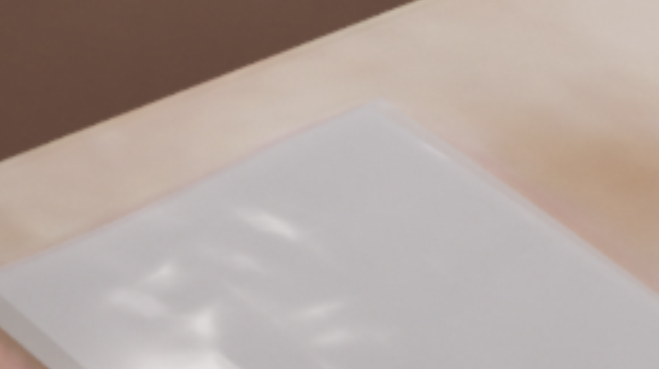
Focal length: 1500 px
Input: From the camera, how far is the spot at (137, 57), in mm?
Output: Estimated at 1394 mm.
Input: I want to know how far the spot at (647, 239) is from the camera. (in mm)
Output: Roughly 351 mm.
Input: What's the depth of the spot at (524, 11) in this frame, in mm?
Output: Roughly 419 mm from the viewpoint.
